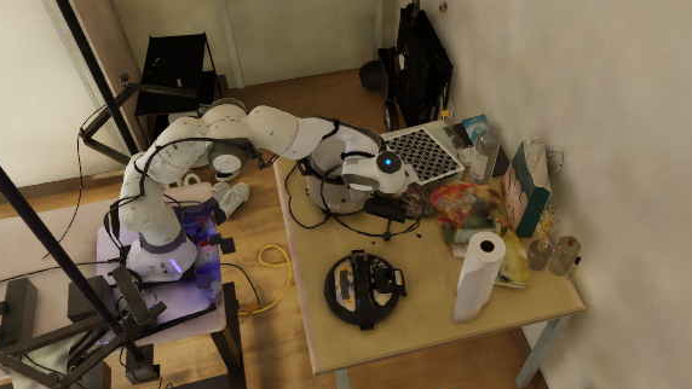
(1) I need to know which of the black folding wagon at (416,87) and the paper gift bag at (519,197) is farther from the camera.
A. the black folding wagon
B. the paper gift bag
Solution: A
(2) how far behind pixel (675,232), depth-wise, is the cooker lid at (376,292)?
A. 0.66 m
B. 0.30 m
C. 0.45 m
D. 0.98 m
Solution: C
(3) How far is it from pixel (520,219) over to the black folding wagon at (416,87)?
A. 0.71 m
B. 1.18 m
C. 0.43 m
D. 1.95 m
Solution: B
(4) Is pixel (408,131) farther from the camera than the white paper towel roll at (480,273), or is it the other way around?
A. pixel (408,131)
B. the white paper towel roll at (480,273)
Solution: A
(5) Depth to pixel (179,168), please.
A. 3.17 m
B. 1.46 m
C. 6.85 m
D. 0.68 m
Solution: B
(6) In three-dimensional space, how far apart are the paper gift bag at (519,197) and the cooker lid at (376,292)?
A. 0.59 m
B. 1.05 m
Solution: A
